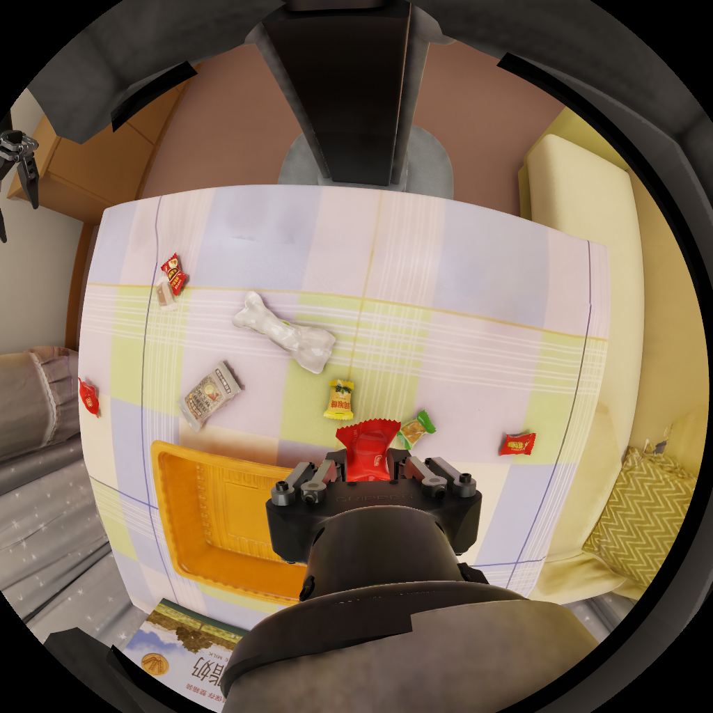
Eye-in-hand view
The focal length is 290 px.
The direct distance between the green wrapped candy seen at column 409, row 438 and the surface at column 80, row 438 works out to 160.0 centimetres.
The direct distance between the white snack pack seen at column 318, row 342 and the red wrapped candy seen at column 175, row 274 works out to 19.5 centimetres.
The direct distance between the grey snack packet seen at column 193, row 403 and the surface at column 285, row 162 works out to 82.4 centimetres.
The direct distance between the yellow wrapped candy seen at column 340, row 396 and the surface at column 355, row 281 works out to 12.2 centimetres.
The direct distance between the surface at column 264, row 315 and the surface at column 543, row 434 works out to 35.2 centimetres.
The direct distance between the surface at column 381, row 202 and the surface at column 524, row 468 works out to 36.0 centimetres.
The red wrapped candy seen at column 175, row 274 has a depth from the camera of 29.6 centimetres.
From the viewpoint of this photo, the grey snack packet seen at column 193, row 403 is 30.0 centimetres away.
